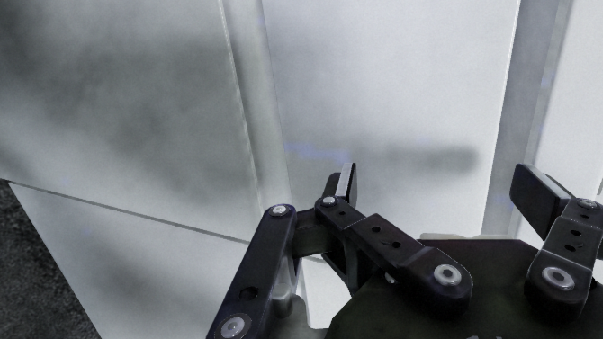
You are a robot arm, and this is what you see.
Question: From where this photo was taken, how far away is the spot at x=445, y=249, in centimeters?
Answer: 8.0

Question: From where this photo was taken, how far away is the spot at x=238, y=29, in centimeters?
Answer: 24.2

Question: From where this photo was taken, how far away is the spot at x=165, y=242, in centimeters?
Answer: 41.6

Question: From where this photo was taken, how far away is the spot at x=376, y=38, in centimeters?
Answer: 16.5

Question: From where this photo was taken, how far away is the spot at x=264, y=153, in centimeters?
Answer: 28.4

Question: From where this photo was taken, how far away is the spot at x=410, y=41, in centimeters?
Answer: 15.5

